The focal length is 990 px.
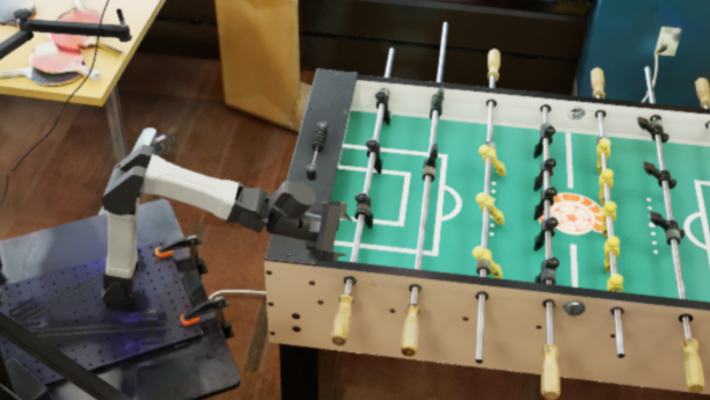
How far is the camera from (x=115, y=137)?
3.35 m

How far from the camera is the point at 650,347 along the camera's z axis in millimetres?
2249

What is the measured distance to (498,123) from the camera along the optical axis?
9.063 ft

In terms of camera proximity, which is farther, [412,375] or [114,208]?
[412,375]

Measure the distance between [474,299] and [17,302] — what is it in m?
1.01

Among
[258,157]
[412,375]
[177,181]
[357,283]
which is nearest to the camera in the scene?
[177,181]

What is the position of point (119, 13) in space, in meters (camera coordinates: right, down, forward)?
(-0.567, -0.449, 2.372)

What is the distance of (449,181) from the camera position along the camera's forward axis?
2.59m

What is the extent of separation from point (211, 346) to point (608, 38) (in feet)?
7.18

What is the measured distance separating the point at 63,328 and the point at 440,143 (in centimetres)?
112.2

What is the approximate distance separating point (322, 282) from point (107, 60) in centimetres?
110.8

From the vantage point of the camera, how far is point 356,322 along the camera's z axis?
2.33 metres

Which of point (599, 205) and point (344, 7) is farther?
point (344, 7)

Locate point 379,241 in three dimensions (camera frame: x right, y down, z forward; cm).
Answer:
(6.0, 10.2, 242.4)

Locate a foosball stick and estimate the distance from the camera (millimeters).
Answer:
(430, 167), 2491 millimeters

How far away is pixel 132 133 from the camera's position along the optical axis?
386.5 cm

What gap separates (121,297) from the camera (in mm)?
2126

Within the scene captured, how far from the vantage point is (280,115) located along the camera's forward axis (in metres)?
3.87
